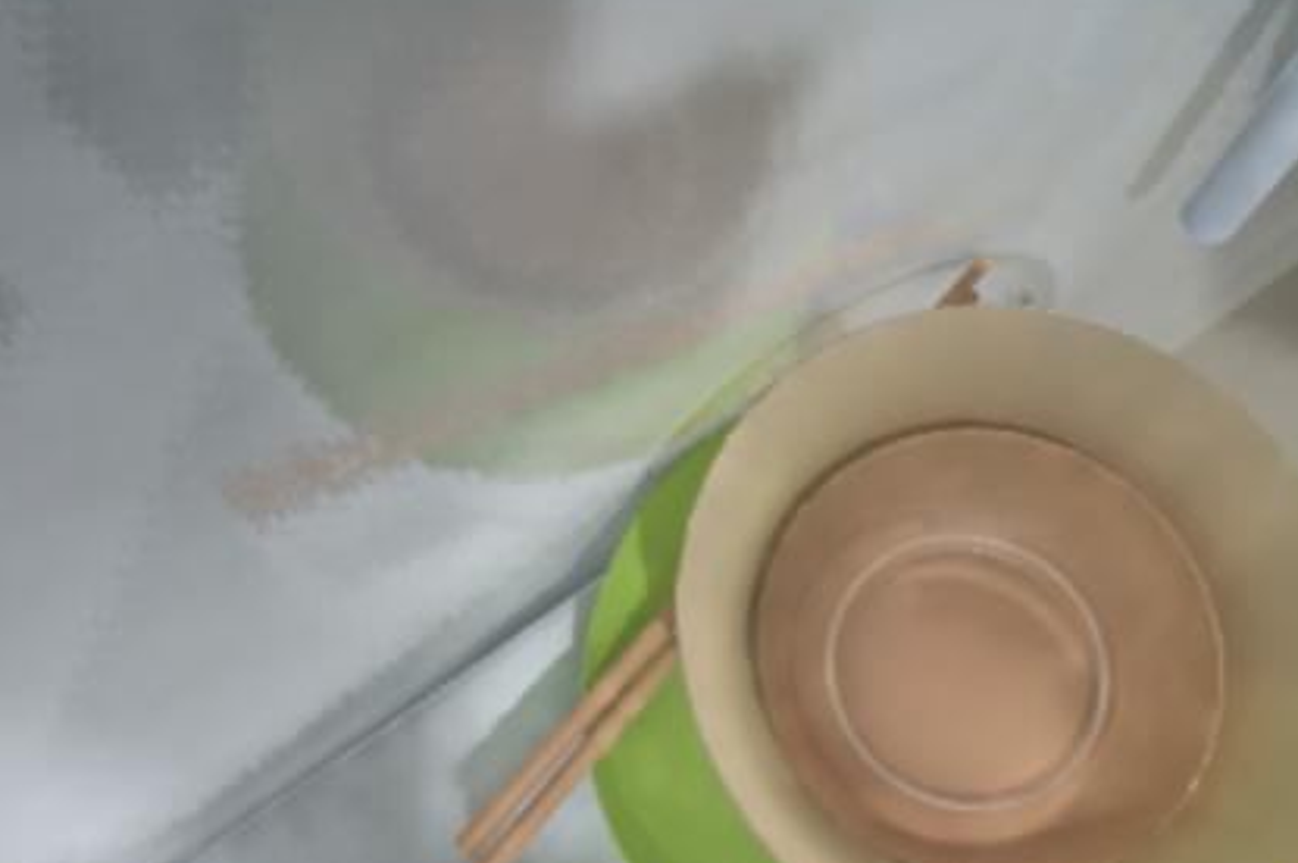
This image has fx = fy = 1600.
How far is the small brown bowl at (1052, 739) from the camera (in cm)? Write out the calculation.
Actual span ≈ 12.5 cm
Opposite edges: (753, 659), (1222, 659)
Apparent span = 1222 − 753 = 469 px
Depth = focal length × actual span ÷ apparent span = 1600 × 12.5 ÷ 469 = 42.6 cm
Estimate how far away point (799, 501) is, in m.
0.456
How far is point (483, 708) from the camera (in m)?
0.496
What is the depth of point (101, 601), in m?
0.294
